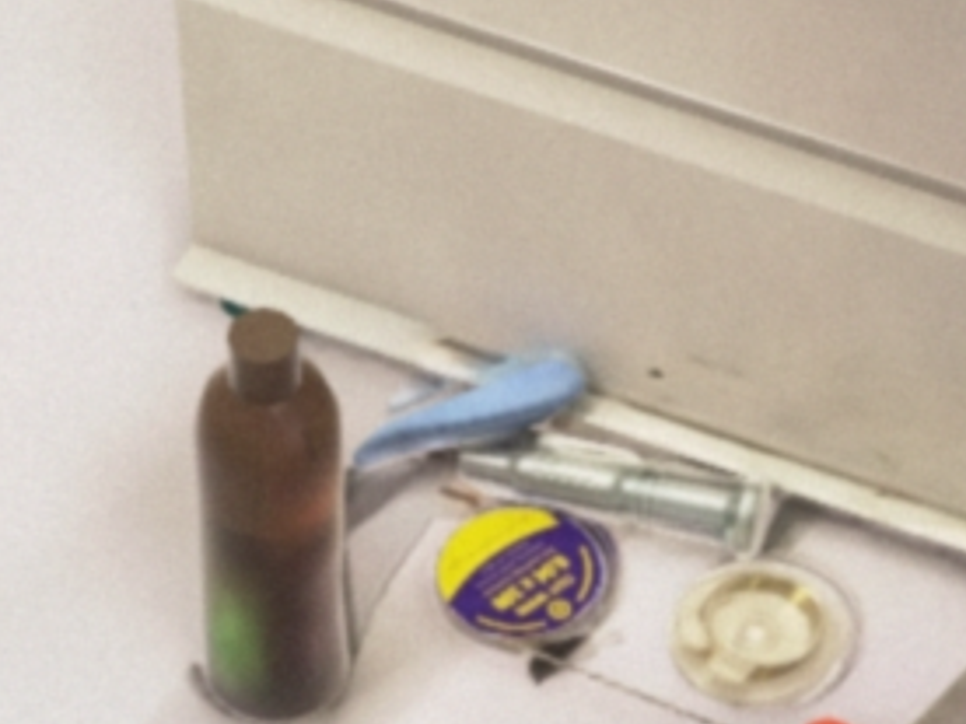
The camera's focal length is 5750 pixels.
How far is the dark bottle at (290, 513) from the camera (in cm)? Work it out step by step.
True size ~ 4.1 cm
Edges: (196, 516), (342, 512)
Apparent size = sqrt((342 - 196)**2 + (516 - 512)**2) = 146 px
Depth = focal length * true size / apparent size = 5750 * 4.1 / 146 = 161.5 cm
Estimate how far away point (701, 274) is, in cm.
170.2
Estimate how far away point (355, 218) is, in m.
1.751
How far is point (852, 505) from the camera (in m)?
1.733
